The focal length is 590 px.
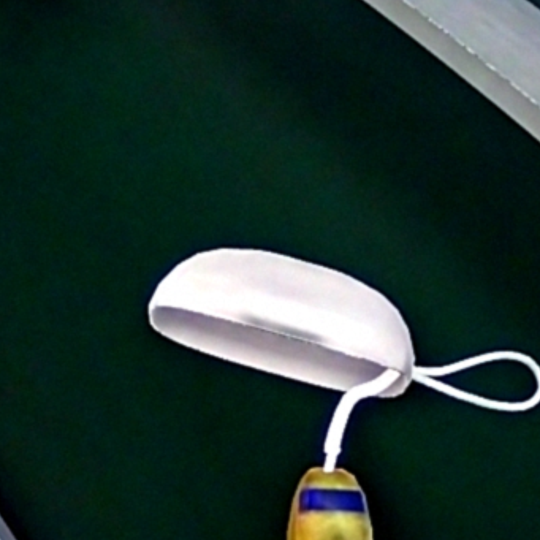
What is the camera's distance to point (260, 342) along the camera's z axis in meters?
0.221

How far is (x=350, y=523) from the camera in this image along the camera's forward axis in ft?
0.521

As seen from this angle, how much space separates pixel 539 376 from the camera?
21.6 centimetres

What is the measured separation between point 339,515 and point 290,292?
0.077 m

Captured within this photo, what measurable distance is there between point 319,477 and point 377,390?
0.042 m

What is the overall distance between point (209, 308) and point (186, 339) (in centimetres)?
2.7

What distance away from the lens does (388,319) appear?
7.91 inches

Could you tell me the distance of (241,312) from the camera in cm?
19.3

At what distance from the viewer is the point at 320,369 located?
216 mm

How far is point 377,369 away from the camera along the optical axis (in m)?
0.216

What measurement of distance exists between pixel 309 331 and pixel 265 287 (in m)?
0.022

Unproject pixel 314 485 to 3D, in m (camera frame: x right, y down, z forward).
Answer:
(0.012, 0.066, 0.170)

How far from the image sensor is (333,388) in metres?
0.212

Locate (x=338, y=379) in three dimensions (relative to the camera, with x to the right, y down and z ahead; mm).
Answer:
(24, 41, 214)

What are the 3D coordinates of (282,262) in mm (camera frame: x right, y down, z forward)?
(5, -3, 212)

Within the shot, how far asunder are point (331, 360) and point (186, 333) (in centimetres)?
5.5

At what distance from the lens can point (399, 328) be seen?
0.657 ft
